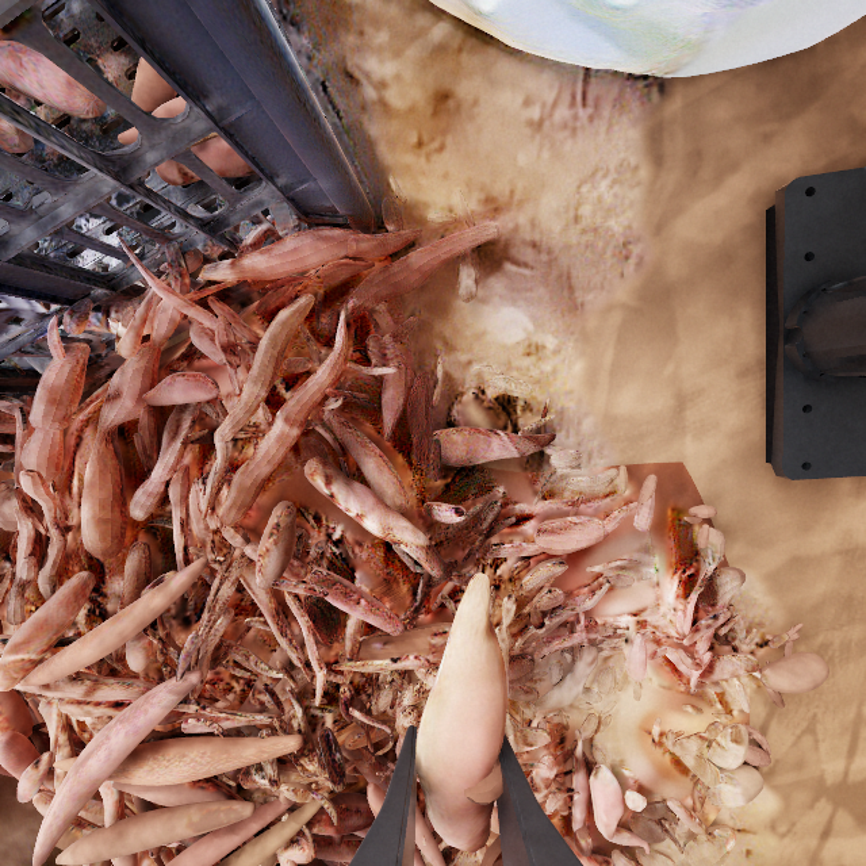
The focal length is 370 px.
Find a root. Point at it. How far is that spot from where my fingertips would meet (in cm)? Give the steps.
Where the fingertips would meet: at (458, 742), depth ≈ 12.0 cm
Root: at (464, 771), depth ≈ 10.2 cm
Forward = object depth − fingertip depth = 10.2 − 12.0 = -1.8 cm
Right of the fingertips ≈ 0.1 cm
Down from the fingertips ≈ -0.7 cm
Distance = √(forward² + right² + down²) = √((-1.8)² + 0.1² + (-0.7)²) = 1.9 cm
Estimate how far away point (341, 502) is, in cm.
23.7
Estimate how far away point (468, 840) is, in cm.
10.9
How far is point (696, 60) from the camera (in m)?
0.23
